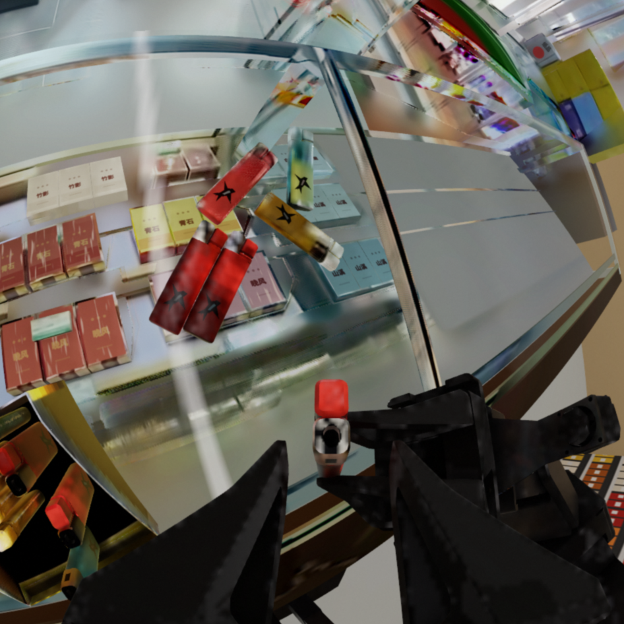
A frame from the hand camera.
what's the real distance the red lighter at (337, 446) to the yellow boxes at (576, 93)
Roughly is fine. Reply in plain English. They're about 199 cm apart.
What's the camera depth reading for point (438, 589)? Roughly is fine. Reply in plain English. Maybe 7 cm.
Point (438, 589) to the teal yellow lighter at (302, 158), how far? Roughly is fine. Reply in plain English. The distance is about 30 cm.
